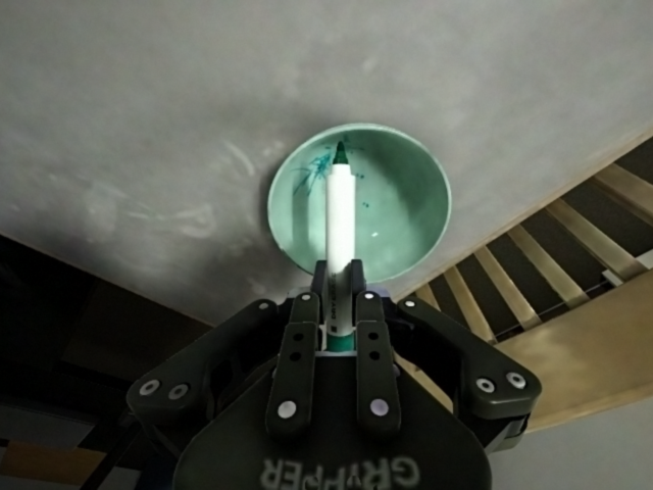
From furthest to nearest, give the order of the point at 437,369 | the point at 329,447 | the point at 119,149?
the point at 119,149
the point at 437,369
the point at 329,447

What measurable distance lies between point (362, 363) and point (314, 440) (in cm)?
2.5

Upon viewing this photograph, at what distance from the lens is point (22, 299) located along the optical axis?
45.7 cm

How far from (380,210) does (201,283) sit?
262mm

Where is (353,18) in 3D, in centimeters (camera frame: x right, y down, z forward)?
(2.2, -17.0, 20.0)

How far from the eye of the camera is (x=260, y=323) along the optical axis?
117 mm

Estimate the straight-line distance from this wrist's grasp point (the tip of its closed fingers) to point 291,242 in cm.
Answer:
9.4

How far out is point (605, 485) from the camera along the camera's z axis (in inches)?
39.32

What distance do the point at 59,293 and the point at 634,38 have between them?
73.7cm

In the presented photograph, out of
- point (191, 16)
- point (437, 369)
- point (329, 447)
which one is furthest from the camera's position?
point (191, 16)

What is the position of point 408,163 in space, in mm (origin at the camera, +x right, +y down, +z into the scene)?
(77, -74, 239)

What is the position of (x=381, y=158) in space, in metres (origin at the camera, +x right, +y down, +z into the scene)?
(0.054, -0.083, 0.252)

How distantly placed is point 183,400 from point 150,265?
335mm

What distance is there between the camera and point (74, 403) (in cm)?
68.4

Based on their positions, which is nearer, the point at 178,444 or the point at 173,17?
the point at 178,444

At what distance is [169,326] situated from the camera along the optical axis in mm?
1708

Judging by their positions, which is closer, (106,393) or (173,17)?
(173,17)

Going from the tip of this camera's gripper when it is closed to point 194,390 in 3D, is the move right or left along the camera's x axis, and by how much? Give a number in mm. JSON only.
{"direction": "left", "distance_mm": 50}

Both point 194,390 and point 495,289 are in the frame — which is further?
point 495,289

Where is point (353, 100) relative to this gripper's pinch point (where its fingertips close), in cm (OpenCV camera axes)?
(1.5, -14.6, 6.0)

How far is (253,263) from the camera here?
35.4cm

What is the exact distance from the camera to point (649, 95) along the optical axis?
21.4 centimetres

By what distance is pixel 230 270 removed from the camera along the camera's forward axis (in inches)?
14.26

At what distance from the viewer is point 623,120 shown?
0.745ft

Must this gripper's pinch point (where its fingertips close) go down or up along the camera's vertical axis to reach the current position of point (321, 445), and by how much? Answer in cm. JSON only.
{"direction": "down", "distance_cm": 3.4}

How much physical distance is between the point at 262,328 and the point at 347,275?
62 mm

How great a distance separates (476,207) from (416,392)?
265 mm
